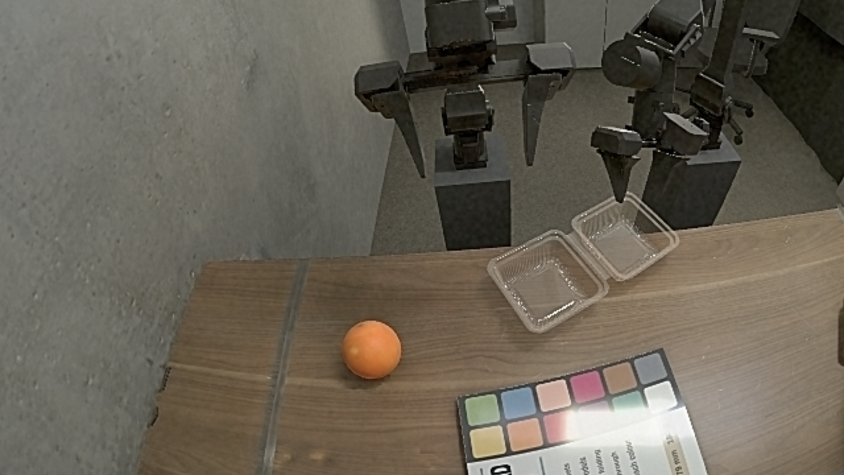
Query: Pick the farther one: the clear clamshell container or the orange ball. Reply in plain English.
Result: My answer is the clear clamshell container.
Query: Find the true width of the orange ball. Reply in plain English.
Result: About 2.9 inches.
